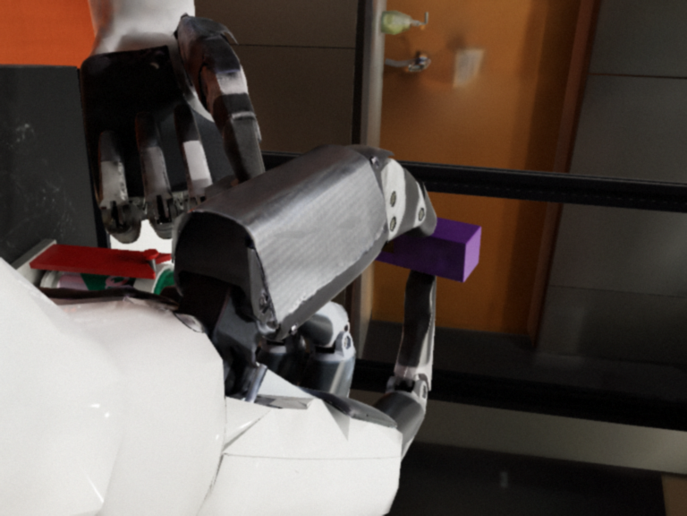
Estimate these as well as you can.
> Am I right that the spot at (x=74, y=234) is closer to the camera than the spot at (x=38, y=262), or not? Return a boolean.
false
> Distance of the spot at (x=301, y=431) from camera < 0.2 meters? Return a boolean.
true
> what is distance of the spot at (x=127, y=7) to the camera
It's about 0.272 meters away.
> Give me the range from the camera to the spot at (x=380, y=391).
Roughly 0.733 meters.
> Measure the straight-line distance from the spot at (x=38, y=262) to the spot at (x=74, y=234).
I get 0.079 meters.
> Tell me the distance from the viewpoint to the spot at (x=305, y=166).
That's 0.111 meters.
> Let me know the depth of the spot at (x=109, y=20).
Approximately 0.273 meters.
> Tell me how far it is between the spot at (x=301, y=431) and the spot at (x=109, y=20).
Approximately 0.260 meters.
